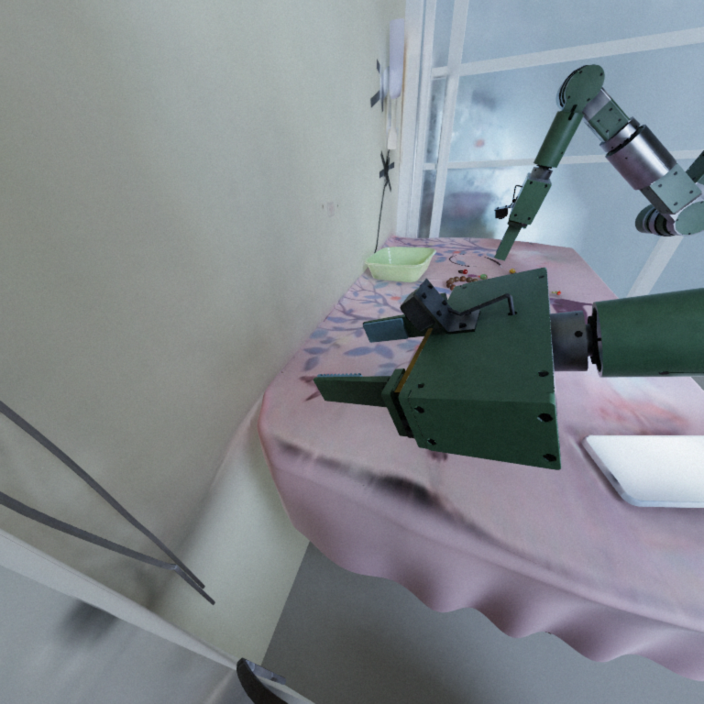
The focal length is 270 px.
Input: Is the green plastic basket near (382, 262) further back in the scene than the smartphone near (655, 474)?
[1] No
[2] Yes
Output: [2]
Input: Is pixel (546, 368) further back in the scene than pixel (700, 182)?
[1] No
[2] Yes
Output: [1]
Input: Is pixel (643, 171) further back in the scene than pixel (417, 392)?
[1] Yes
[2] No
Output: [1]
